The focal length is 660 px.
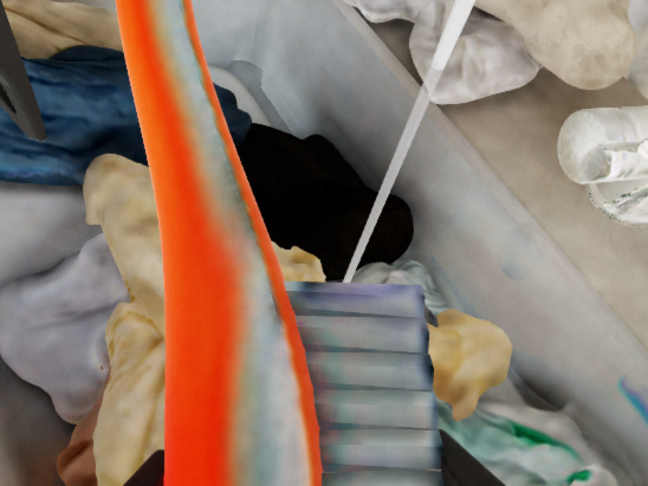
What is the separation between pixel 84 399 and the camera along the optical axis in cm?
39.9

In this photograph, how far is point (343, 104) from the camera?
525mm

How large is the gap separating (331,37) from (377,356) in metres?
0.45

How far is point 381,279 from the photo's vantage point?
1.483 ft

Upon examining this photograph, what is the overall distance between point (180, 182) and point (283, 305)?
0.093ft

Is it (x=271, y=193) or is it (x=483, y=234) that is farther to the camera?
(x=271, y=193)

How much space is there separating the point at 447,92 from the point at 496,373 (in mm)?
175

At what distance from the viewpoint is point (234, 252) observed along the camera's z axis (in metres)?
0.10

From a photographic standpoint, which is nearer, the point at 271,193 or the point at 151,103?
the point at 151,103

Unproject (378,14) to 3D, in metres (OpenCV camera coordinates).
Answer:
(0.038, -0.159, 0.459)

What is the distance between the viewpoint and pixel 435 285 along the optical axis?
48.8 cm

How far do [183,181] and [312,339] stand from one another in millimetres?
35

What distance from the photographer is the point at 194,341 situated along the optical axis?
95 mm

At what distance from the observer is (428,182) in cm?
46.3

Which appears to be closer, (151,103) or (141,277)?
(151,103)

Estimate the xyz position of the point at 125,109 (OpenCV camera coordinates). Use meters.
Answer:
(-0.127, -0.085, 0.417)

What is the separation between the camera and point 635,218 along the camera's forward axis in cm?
39.5
